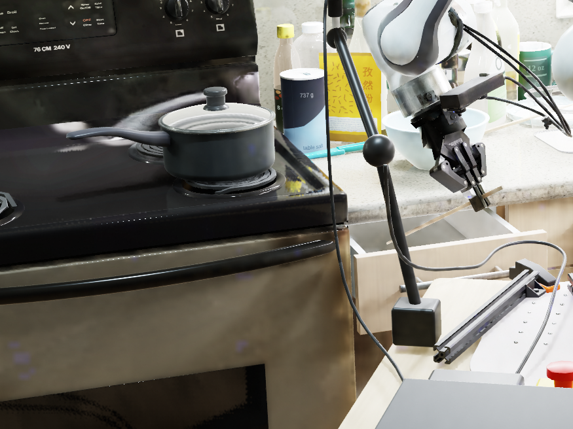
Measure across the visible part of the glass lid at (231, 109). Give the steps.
Actual size ≈ 16.1 cm
Opposite edges: (169, 112), (267, 108)
Size in pixels = √((267 − 169)² + (112 − 108)²) = 98 px
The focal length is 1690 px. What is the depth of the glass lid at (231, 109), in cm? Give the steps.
Distance = focal length × actual size ÷ size in pixels = 1690 × 16.1 ÷ 98 = 277.6 cm
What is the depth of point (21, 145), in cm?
298.2
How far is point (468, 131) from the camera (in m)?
2.842
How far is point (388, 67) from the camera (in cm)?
261.5
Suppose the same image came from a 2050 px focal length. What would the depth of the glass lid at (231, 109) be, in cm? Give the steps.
Distance = focal length × actual size ÷ size in pixels = 2050 × 16.1 ÷ 98 = 336.8 cm
